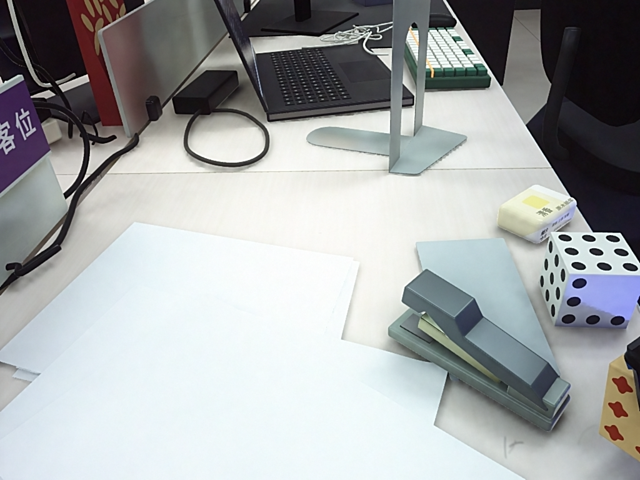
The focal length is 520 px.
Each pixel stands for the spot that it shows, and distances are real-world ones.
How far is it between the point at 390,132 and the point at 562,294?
11.83 inches

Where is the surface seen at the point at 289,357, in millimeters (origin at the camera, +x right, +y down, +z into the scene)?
(-24, 92, 409)

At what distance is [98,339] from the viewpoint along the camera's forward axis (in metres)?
0.437

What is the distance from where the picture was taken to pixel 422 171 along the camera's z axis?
0.661m

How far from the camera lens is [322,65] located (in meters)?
0.990

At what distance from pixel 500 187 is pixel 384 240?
17.9 centimetres

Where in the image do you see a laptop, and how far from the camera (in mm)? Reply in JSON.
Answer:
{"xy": [327, 81], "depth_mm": 909}

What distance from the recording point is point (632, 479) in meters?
0.320

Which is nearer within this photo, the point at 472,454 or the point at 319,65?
the point at 472,454

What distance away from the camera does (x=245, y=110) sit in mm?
868

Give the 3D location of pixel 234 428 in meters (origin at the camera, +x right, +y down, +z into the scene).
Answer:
(-0.060, 0.131, 0.359)

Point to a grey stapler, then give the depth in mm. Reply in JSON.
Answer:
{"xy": [498, 359], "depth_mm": 350}

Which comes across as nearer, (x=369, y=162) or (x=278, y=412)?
(x=278, y=412)

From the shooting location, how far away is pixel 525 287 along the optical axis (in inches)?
18.48

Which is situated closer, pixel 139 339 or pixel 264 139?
pixel 139 339

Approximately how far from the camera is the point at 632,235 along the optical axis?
3.538 ft

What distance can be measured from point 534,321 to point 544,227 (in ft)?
0.397

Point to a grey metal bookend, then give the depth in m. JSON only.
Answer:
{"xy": [425, 144], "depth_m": 0.720}

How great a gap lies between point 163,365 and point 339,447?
15.6 cm

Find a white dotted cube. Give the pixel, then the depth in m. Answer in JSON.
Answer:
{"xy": [584, 290], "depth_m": 0.403}

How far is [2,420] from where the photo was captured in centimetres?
37.5
